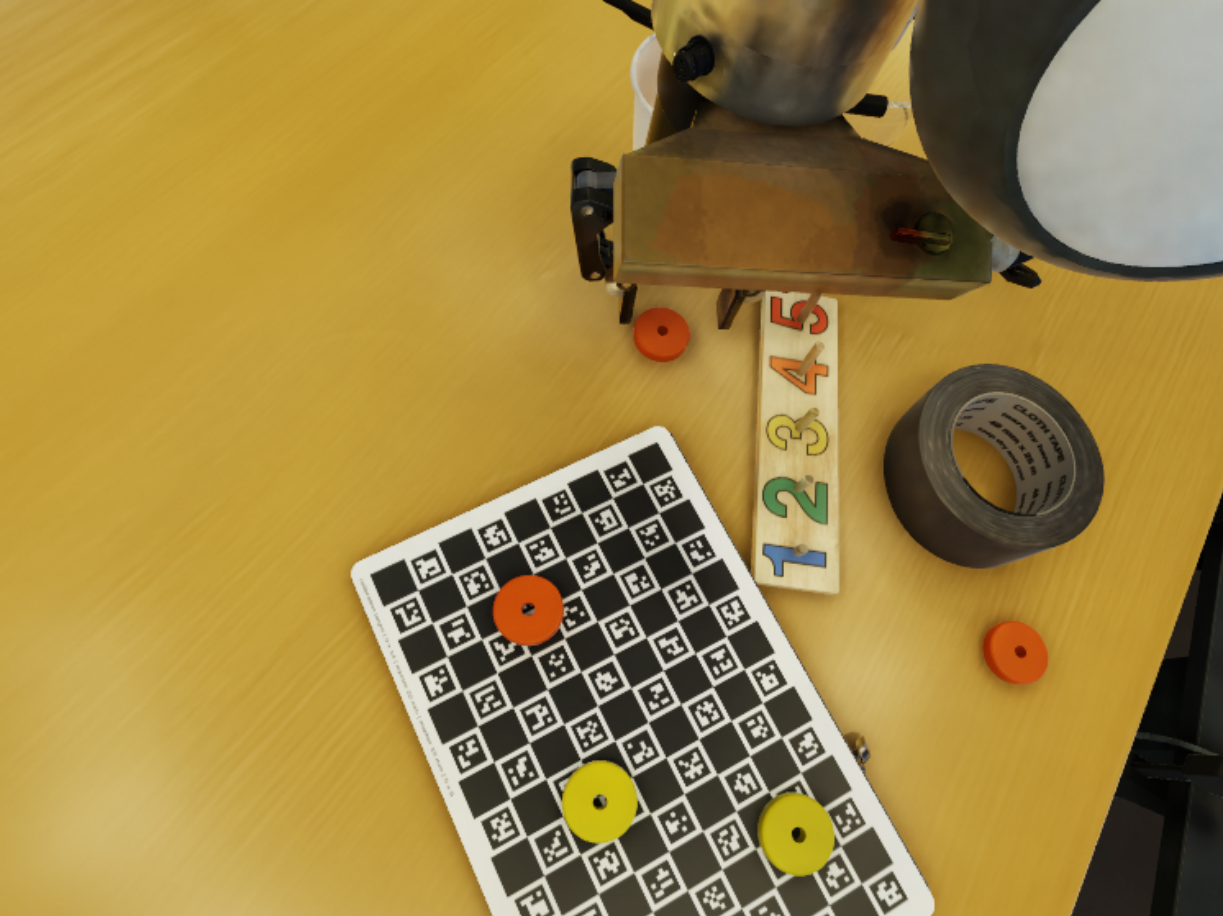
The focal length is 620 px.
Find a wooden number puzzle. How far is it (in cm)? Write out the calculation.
Position in the image: (807, 492)
Edges: (755, 443), (837, 443)
Size in pixels = 837 - 755 = 82 px
Actual size ≈ 5.4 cm
Distance = focal length * actual size / size in pixels = 620 * 5.4 / 82 = 40.8 cm
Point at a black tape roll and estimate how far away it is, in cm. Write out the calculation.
Position in the image: (1036, 426)
Edges: (890, 500), (1088, 428)
Size in pixels = sqrt((1088 - 890)^2 + (500 - 428)^2) = 211 px
Actual size ≈ 12.6 cm
Distance = focal length * actual size / size in pixels = 620 * 12.6 / 211 = 37.0 cm
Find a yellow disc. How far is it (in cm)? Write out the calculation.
Position in the image: (623, 813)
Edges: (562, 802), (637, 802)
Size in pixels = 637 - 562 = 75 px
Actual size ≈ 3.8 cm
Distance = focal length * actual size / size in pixels = 620 * 3.8 / 75 = 31.4 cm
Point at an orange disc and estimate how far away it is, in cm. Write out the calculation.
Position in the image: (543, 625)
Edges: (493, 610), (563, 610)
Size in pixels = 563 - 493 = 70 px
Actual size ≈ 3.8 cm
Distance = focal length * actual size / size in pixels = 620 * 3.8 / 70 = 33.7 cm
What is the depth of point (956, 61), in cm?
11.6
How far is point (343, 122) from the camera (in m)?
0.440
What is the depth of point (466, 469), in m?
0.375
